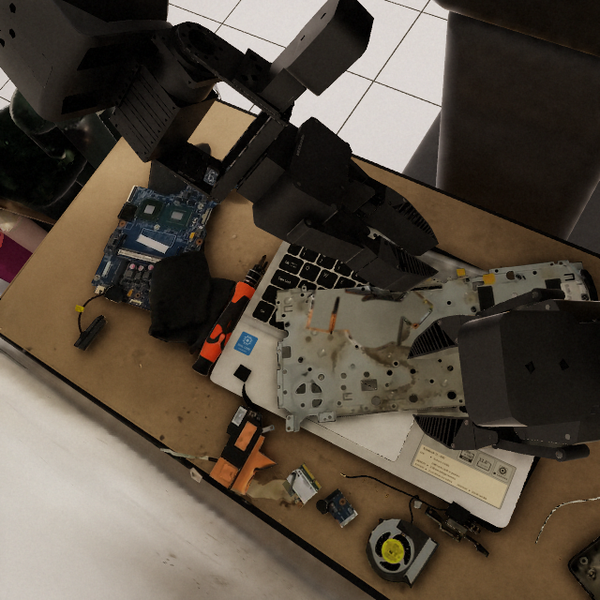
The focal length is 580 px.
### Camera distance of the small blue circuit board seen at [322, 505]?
48.7 centimeters

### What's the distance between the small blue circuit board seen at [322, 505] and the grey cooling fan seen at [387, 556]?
6.5 centimeters

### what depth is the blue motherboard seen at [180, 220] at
60.5 centimeters

